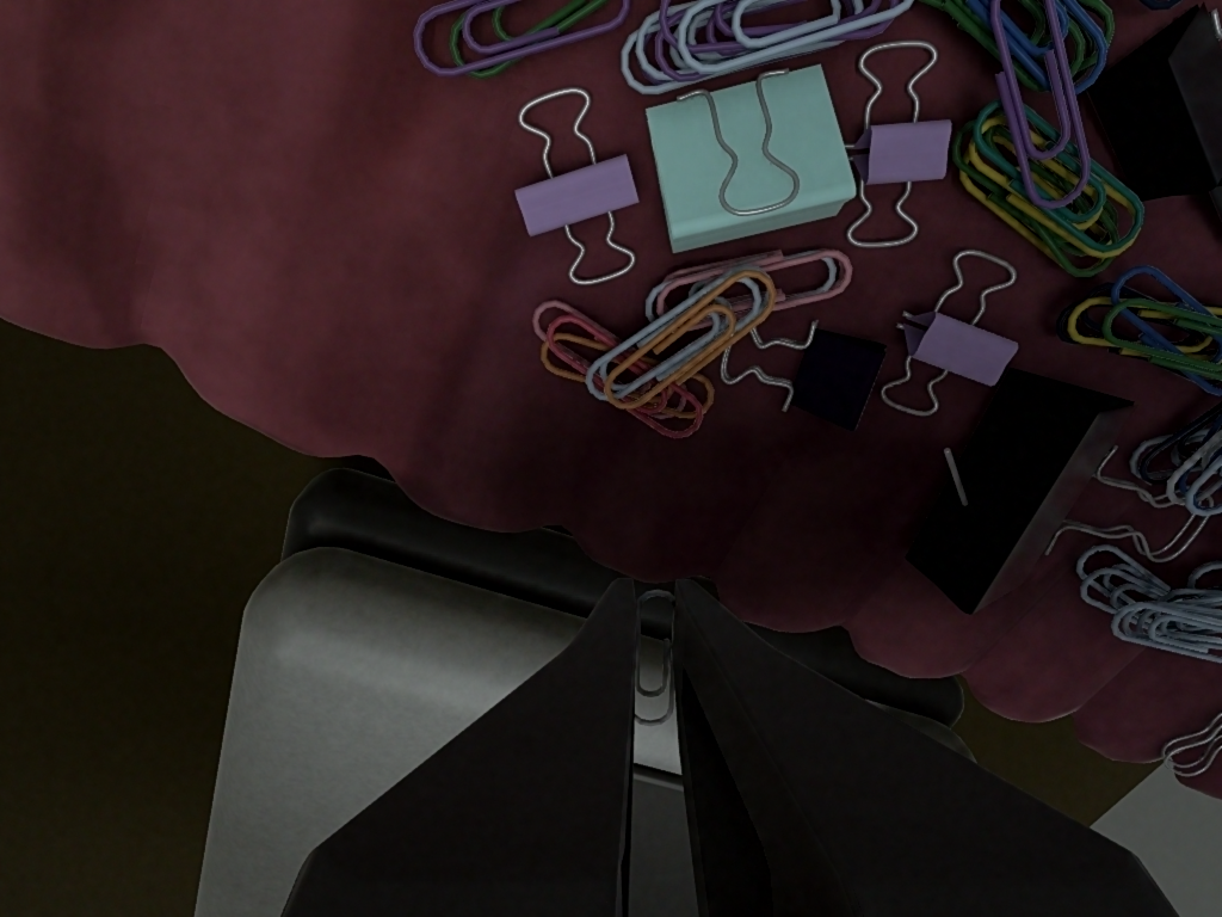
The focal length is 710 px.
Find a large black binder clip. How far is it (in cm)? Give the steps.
Position in the image: (1023, 469)
Edges: (975, 612), (1137, 408)
Span in pixels = sqrt((1137 - 975)^2 + (612 - 408)^2) = 260 px
Actual span: about 4.4 cm
Distance = focal length * actual span / span in pixels = 710 * 4.4 / 260 = 12.0 cm
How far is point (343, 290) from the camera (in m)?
0.12
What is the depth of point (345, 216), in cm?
10.9
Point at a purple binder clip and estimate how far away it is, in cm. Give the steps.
Position in the image: (966, 344)
Edges: (919, 315), (1003, 369)
Span in pixels = sqrt((1003 - 919)^2 + (369 - 315)^2) = 100 px
Actual span: about 1.5 cm
Distance = focal length * actual span / span in pixels = 710 * 1.5 / 100 = 10.7 cm
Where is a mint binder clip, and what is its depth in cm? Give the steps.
Position in the image: (794, 136)
Edges: (658, 176), (841, 134)
Span in pixels = sqrt((841 - 658)^2 + (176 - 134)^2) = 188 px
Actual span: about 2.5 cm
Distance = focal length * actual span / span in pixels = 710 * 2.5 / 188 = 9.4 cm
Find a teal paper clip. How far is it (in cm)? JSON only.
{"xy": [988, 108], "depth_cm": 9.2}
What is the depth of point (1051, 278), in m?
0.11
